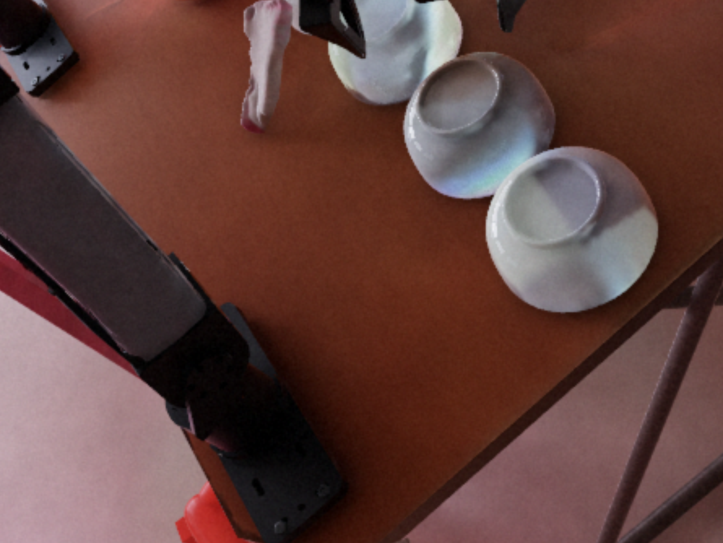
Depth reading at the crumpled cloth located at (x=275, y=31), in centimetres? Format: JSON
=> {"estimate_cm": 77.8}
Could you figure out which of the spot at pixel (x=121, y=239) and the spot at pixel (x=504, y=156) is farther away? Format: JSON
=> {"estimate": "spot at pixel (x=504, y=156)"}
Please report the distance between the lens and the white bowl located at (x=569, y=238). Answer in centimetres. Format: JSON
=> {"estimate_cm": 60.7}
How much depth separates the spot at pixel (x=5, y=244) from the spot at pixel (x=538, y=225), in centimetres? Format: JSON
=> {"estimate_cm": 11.3}
